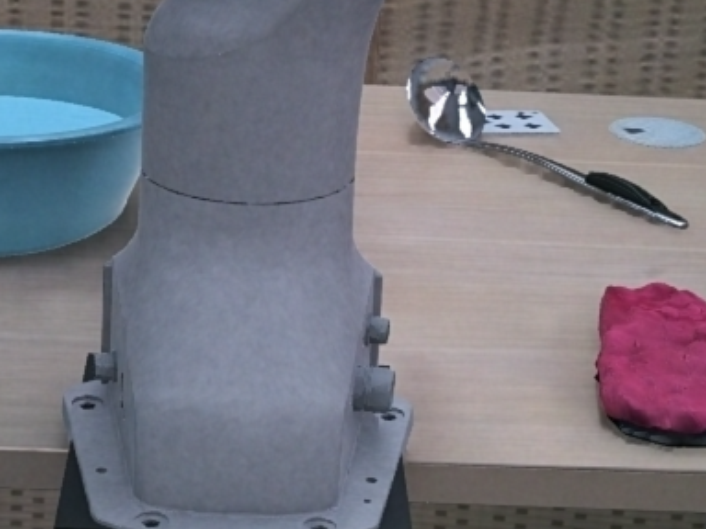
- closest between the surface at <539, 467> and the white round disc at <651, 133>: the surface at <539, 467>
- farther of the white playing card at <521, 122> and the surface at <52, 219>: the white playing card at <521, 122>
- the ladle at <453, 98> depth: 166 cm
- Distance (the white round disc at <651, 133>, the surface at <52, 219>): 56 cm
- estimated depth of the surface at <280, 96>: 99 cm
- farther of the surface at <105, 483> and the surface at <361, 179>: the surface at <361, 179>
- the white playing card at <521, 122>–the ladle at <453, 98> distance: 6 cm
